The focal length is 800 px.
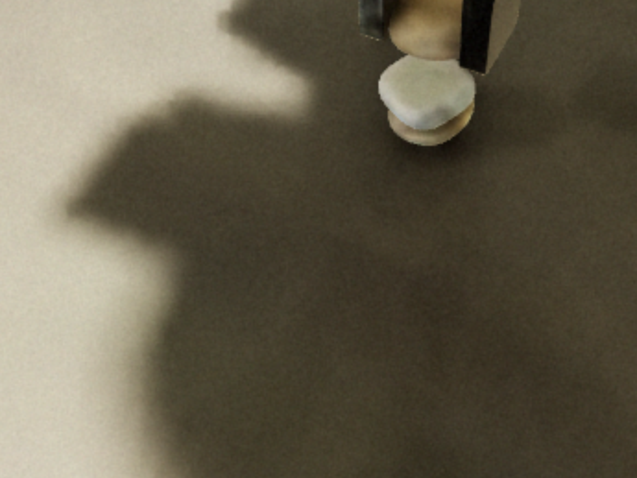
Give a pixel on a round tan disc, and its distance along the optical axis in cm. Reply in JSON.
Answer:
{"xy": [436, 17], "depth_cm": 19.2}

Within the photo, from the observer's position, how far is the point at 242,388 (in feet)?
0.63

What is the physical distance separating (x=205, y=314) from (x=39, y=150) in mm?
79

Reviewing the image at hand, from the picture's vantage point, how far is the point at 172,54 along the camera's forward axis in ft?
0.85

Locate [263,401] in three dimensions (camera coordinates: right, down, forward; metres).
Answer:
(-0.013, 0.039, 0.190)

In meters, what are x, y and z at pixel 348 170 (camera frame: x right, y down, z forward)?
(0.008, -0.019, 0.226)

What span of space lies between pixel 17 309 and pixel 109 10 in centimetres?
11.4

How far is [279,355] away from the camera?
0.20 meters

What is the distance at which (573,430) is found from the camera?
17.9 centimetres

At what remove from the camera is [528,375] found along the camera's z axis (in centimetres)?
18.7

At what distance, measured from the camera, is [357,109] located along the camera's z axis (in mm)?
238

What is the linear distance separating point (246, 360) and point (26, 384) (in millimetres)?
55

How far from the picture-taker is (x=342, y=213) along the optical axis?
0.715ft

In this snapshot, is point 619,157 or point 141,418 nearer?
point 141,418

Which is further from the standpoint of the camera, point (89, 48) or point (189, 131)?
point (89, 48)

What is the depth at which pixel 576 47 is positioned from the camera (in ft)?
0.80

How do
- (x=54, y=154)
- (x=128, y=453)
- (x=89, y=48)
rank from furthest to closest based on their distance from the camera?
(x=89, y=48)
(x=54, y=154)
(x=128, y=453)

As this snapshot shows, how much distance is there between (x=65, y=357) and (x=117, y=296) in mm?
20
